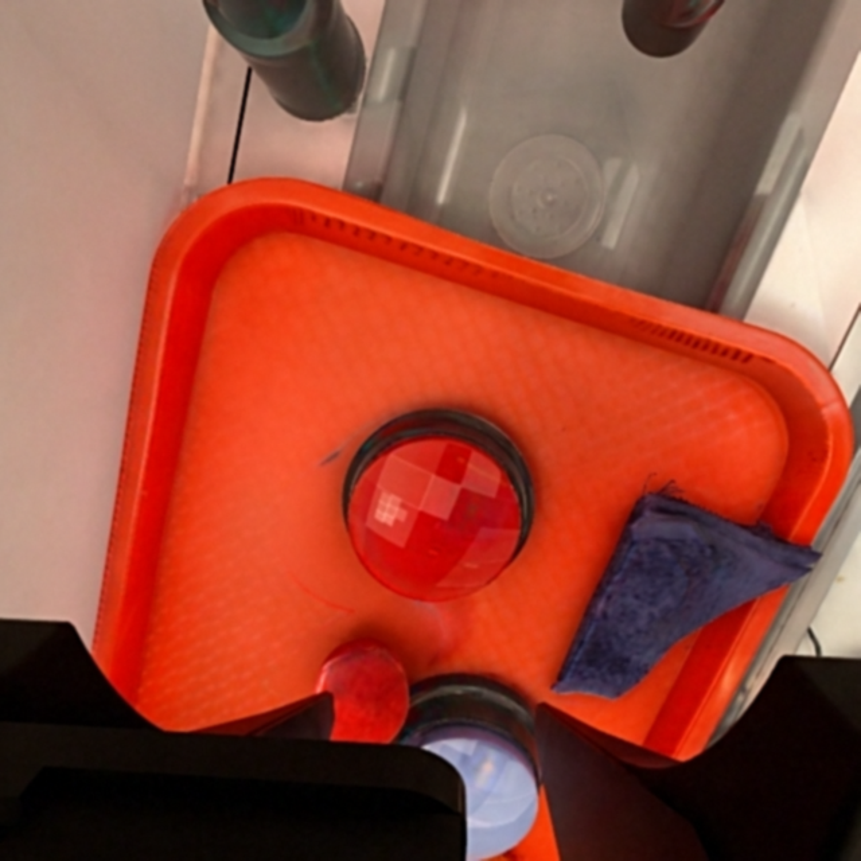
Relative to the fingertips, is the red button at column 424, row 478 or the dark blue cloth at column 677, row 558 nearer?
=> the red button
how much distance between gripper fingers and the point at column 767, row 386
Measure in millimetres.
=> 186 millimeters
The point at column 489, row 404: how do the jaws need to move on all three axes to get there, in millimetres?
=> right by 20 millimeters, up by 68 millimeters, forward by 97 millimeters
